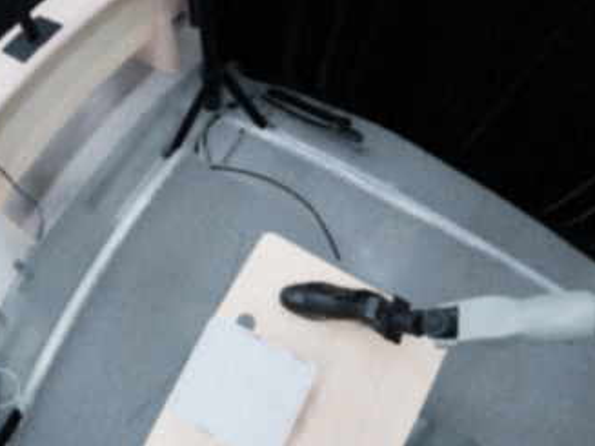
**Question:** Which object has the greater depth, the spot at (277, 259) or the spot at (528, 283)?
**Answer:** the spot at (528, 283)

**Question:** How far away does the spot at (126, 257) sit from the point where this was shot?
**Answer:** roughly 1.78 m

**Question:** What's the camera depth reading for the spot at (84, 264)?
**Answer:** roughly 1.75 m

**Question:** What distance separates the spot at (344, 201) from the camera?
**Answer:** roughly 1.96 m

**Question:** How far is the spot at (106, 204) from me, looking through this camera?
**Answer:** roughly 1.87 m

**Question:** distance camera the spot at (524, 279)
**Answer:** roughly 1.87 m

**Question:** Between the spot at (106, 204) and the spot at (126, 257), how far is it?
**Answer:** roughly 0.30 m

